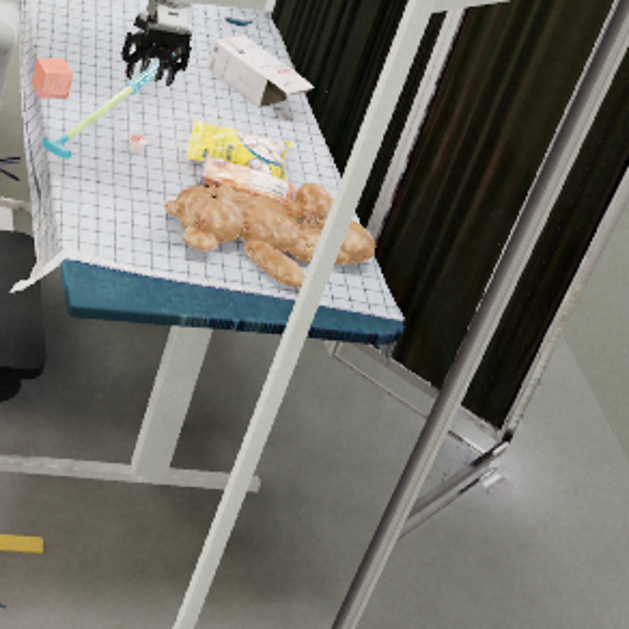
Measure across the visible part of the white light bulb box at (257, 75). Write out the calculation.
Actual span ≈ 22.8 cm
Opposite edges: (214, 43), (286, 97)
Apparent span = √((286 - 214)² + (97 - 43)²) = 90 px
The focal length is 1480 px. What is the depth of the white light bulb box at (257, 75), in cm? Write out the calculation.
Distance = focal length × actual span / apparent span = 1480 × 22.8 / 90 = 374.9 cm
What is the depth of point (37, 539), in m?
3.283
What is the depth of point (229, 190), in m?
3.138
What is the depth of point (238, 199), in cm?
324.1
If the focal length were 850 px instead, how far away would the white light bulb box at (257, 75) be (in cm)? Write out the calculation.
Distance = focal length × actual span / apparent span = 850 × 22.8 / 90 = 215.3 cm
